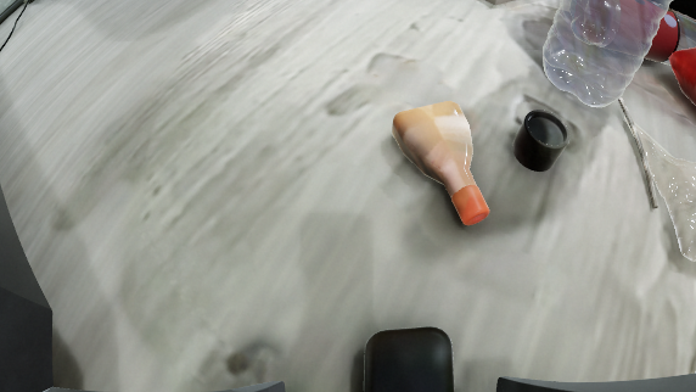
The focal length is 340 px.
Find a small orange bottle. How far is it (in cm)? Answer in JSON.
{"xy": [415, 129], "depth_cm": 14.7}
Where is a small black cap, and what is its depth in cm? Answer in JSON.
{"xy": [529, 141], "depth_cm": 14.3}
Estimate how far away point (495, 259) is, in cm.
13.0
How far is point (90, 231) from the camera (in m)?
0.134
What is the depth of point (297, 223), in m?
0.140
